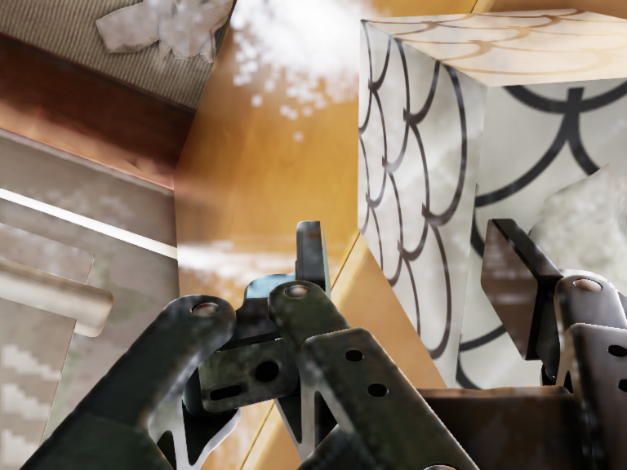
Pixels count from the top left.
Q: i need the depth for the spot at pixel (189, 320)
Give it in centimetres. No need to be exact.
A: 11
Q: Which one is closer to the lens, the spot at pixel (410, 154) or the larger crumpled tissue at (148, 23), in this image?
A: spot at pixel (410, 154)
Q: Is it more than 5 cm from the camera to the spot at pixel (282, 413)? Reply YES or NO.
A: YES
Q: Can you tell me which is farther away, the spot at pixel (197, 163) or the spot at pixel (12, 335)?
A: spot at pixel (197, 163)
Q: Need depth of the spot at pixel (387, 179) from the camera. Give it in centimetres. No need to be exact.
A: 26
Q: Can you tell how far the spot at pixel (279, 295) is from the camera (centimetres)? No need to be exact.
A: 12
